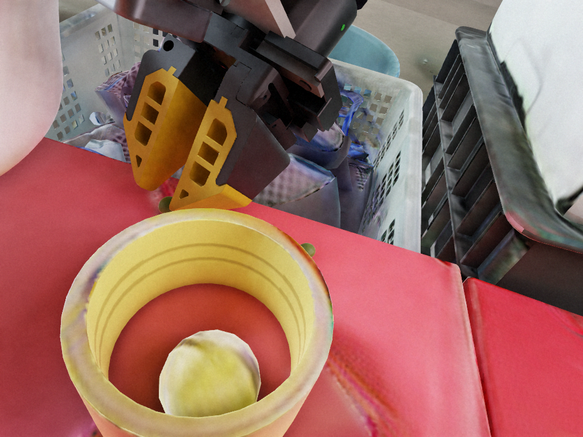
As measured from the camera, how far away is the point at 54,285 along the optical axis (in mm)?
181

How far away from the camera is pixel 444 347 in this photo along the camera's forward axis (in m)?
0.20

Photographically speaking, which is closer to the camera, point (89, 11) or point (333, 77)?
point (333, 77)

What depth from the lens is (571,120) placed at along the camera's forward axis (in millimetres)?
231

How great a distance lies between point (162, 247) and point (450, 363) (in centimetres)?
14.4

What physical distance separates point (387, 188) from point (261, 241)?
311 mm

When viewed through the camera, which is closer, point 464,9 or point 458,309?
point 458,309

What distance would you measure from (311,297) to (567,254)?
17.0 cm

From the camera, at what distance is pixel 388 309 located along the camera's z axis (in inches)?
8.08

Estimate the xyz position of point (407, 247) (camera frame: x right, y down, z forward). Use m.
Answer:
(0.096, 0.024, 0.325)

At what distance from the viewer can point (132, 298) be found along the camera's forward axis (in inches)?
6.67

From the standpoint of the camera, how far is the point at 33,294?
17.6 cm

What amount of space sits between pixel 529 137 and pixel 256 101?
20.6 cm

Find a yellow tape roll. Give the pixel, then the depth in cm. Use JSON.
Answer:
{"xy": [145, 244], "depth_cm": 15.6}

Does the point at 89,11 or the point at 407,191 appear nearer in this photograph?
the point at 407,191

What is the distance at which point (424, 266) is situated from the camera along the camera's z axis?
231 mm

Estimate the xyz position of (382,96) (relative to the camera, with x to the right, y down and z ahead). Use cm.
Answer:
(12.8, -17.2, 55.5)

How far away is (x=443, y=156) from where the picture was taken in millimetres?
363
